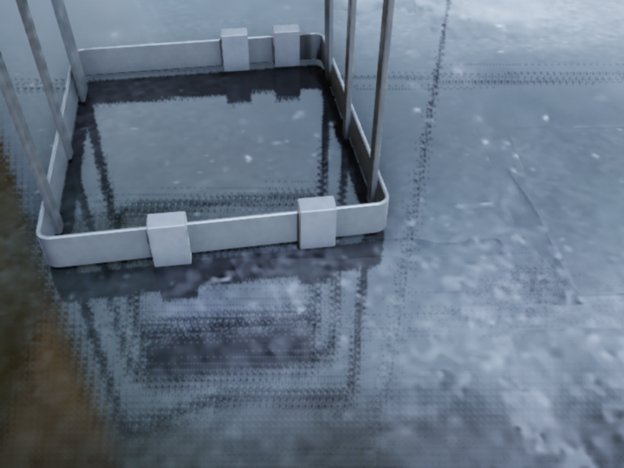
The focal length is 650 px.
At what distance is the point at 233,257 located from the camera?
235mm

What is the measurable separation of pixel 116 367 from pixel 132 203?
0.256 ft

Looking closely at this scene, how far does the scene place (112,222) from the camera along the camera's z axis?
24.8 cm

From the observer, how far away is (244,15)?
38.1cm

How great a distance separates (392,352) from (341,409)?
1.05 inches

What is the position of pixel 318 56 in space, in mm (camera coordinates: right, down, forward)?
(4, -91, 337)

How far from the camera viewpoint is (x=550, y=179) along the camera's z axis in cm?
27.0

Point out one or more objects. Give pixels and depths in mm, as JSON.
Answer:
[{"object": "metal dish rack", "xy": [333, 220], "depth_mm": 229}]

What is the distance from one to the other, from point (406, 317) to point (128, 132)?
154mm

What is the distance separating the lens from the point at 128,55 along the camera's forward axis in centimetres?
32.1

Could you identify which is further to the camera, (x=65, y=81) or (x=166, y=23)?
(x=166, y=23)

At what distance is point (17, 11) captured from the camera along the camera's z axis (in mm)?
381

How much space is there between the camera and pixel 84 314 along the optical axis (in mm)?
215

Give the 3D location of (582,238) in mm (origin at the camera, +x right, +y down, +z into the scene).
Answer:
(101, 2, 244)

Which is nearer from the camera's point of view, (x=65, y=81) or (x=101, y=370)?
(x=101, y=370)

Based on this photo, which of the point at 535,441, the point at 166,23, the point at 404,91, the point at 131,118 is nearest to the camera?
the point at 535,441

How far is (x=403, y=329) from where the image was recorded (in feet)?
0.694
